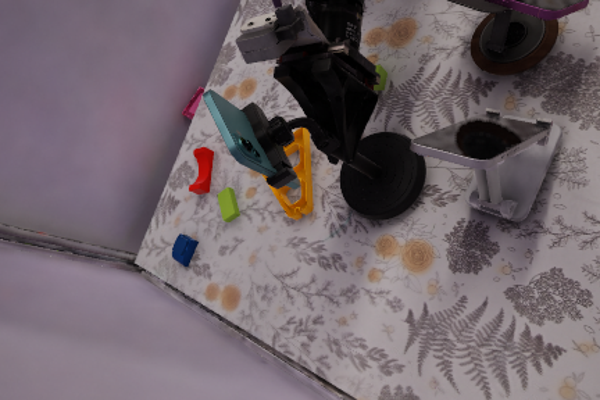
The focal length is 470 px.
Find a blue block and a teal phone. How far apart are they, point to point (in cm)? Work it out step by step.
Blue block: pixel (185, 249), depth ~ 75.5 cm
Teal phone: pixel (243, 145), depth ~ 37.1 cm
Difference across the image ~ 18.3 cm
Depth difference = 75.5 - 37.1 = 38.4 cm
Straight-line distance = sqrt(difference across the image**2 + depth difference**2) = sqrt(18.3**2 + 38.4**2) = 42.5 cm
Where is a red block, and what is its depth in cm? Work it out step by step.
Position in the image: (207, 159)
Edge pixels: (198, 194), (204, 147)
Apparent size = sqrt((204 - 198)**2 + (194 - 147)**2) = 47 px
Physical size ~ 8.0 cm
Depth = focal length * physical size / apparent size = 470 * 8.0 / 47 = 80.0 cm
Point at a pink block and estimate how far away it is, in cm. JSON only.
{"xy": [195, 100], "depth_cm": 89.9}
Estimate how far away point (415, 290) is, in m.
0.54
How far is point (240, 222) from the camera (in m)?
0.73
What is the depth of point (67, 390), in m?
0.36
